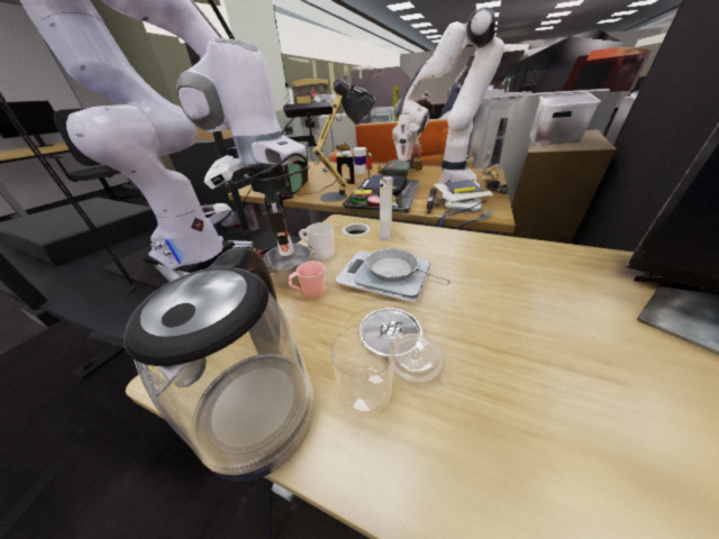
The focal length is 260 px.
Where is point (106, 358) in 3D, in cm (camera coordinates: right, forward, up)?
(-134.4, 135.2, -47.4)

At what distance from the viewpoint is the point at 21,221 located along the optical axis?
3.263 ft

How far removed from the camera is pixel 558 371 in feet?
1.346

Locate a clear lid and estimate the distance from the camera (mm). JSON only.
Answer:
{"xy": [417, 363], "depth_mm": 405}

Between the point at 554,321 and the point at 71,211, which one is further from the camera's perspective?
the point at 71,211

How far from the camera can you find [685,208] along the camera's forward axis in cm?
40.1

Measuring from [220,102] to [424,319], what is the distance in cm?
53.2

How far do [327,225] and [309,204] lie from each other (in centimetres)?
67.1

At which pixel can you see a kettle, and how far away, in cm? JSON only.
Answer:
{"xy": [199, 340], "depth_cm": 20.2}

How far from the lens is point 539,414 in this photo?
0.358m

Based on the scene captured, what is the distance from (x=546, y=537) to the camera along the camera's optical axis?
0.262 m

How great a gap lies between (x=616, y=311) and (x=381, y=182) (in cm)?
58.6

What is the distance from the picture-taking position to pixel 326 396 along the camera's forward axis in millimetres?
393

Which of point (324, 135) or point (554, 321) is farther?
point (324, 135)

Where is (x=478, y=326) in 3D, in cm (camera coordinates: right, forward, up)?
(23.0, 49.4, -11.0)

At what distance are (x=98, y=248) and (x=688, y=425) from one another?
1.550 meters

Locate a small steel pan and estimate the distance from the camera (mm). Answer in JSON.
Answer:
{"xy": [404, 261], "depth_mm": 635}

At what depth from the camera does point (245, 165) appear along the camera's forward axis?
0.481 metres

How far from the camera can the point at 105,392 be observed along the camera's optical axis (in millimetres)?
1223

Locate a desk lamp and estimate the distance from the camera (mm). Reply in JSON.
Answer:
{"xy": [358, 103], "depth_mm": 1147}
